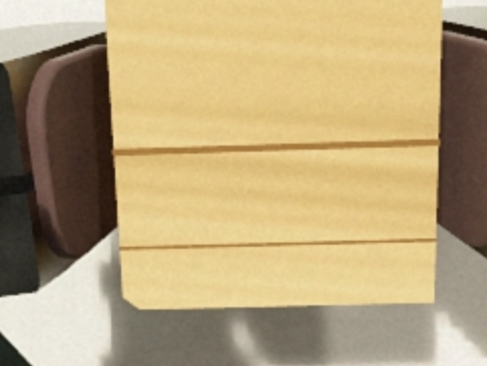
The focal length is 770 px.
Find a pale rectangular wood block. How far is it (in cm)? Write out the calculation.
Pixel: (213, 176)
Edge pixels: (113, 143), (438, 134)
Size in the image = sqrt((438 - 113)^2 + (143 - 134)^2) = 325 px
Actual size ≈ 4.7 cm
Depth = focal length * actual size / size in the image = 770 * 4.7 / 325 = 11.1 cm
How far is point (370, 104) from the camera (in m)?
0.11
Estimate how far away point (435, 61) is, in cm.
10.9
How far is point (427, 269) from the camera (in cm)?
11.6
